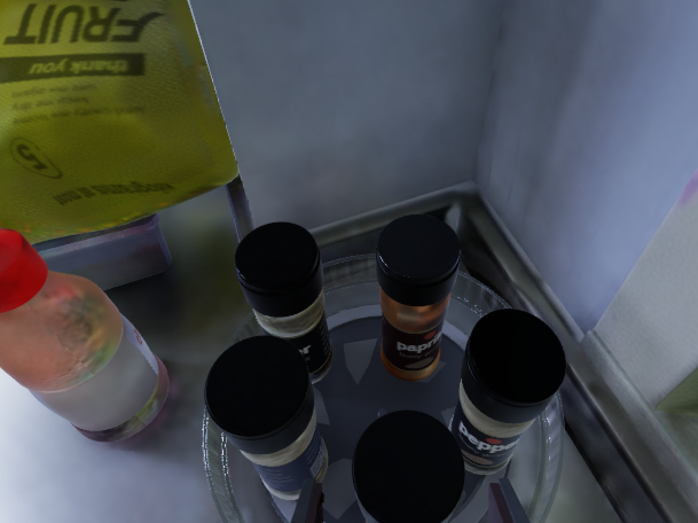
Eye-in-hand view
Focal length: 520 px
The gripper needs to line up with the red capped sauce bottle @ 55,330; what side-to-side move does that take?
Answer: left by 15.7 centimeters
Please state the horizontal and vertical adjustment that aligns the gripper's axis with the spice jar @ 261,249.
Answer: left by 6.5 centimeters and up by 7.2 centimeters
Is the gap between the fingertips and the small orange spice jar @ 410,241 smaller than 5.7 centimeters?
Answer: nope
